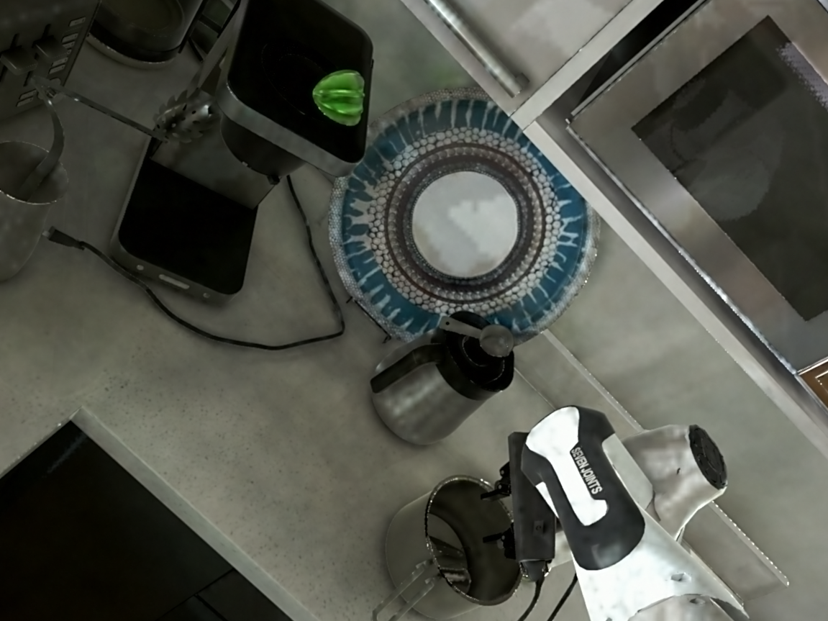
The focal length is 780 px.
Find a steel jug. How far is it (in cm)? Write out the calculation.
Location: (415, 406)
Endpoints: (411, 341), (471, 414)
Size in the image = √((471 - 411)² + (414 - 341)²) = 94 px
True size ≈ 13.9 cm
Depth = focal length · true size / size in the image = 780 · 13.9 / 94 = 115.3 cm
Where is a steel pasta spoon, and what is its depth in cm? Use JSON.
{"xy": [190, 107], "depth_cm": 102.0}
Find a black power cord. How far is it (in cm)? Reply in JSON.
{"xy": [57, 237], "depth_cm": 91.7}
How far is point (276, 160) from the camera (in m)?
0.92
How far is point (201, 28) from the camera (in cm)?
132.3
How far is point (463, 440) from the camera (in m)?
1.26
